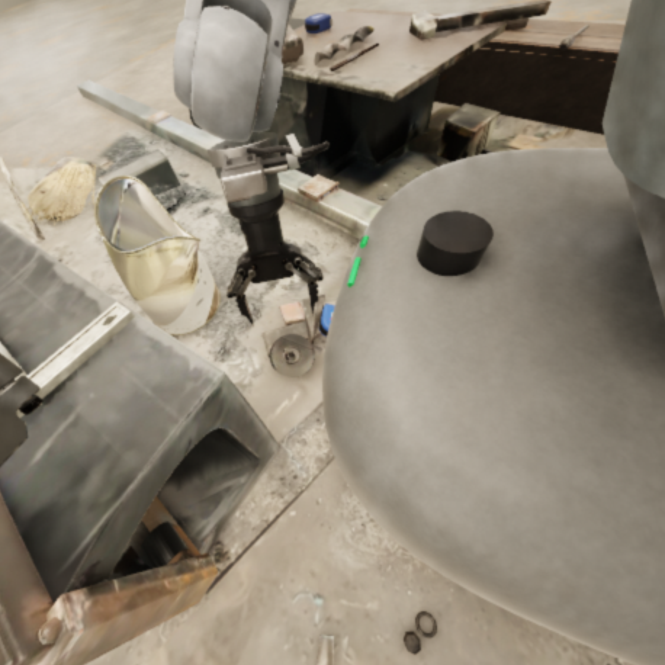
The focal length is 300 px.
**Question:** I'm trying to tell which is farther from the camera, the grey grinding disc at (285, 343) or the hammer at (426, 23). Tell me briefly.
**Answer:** The hammer is further away.

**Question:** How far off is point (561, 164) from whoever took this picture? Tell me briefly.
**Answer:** Point (561, 164) sits about 419 millimeters away.

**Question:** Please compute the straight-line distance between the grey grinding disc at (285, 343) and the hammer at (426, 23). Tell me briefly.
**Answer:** roughly 763 millimeters

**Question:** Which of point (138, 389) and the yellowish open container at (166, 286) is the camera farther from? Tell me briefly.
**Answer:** That's the yellowish open container at (166, 286).

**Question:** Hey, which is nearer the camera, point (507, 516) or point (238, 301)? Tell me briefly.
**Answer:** It's point (507, 516).

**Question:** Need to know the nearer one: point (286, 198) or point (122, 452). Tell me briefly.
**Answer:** The nearer one is point (122, 452).

